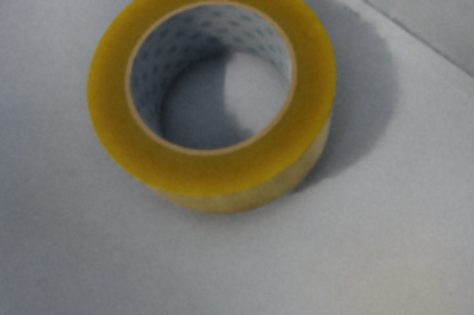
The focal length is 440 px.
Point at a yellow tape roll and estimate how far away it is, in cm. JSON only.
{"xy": [198, 179], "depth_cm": 19.0}
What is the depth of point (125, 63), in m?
0.210
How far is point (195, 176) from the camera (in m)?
0.191
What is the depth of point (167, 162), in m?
0.193
